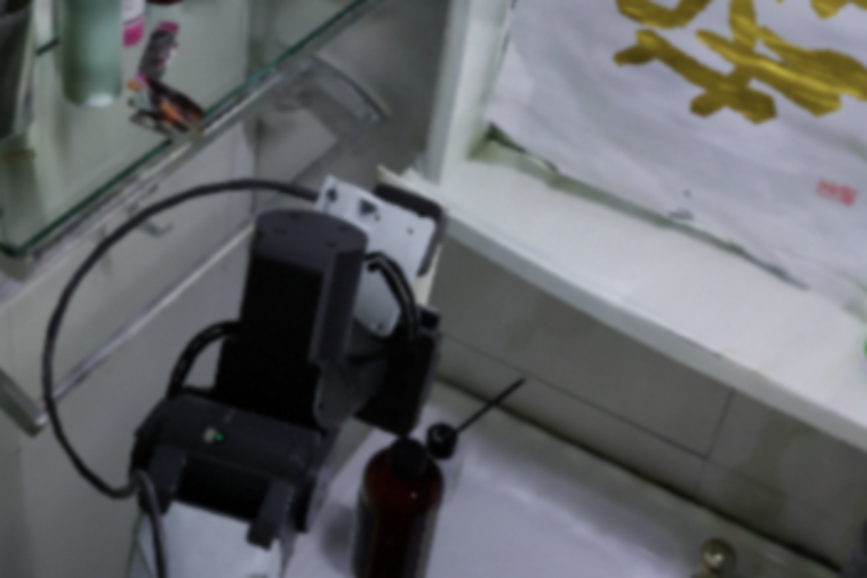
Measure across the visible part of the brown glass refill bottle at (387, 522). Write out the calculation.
Real span ~ 6.8 cm
Edges: (353, 516), (434, 531)
Apparent span = sqrt((434 - 353)**2 + (531 - 516)**2) = 82 px
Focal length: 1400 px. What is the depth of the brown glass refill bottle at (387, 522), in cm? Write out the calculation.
Distance = focal length * real span / apparent span = 1400 * 6.8 / 82 = 116.1 cm
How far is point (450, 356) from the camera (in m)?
1.348
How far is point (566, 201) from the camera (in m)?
1.125
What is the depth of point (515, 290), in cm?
126.4
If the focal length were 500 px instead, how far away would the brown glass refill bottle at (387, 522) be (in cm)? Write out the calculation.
Distance = focal length * real span / apparent span = 500 * 6.8 / 82 = 41.5 cm
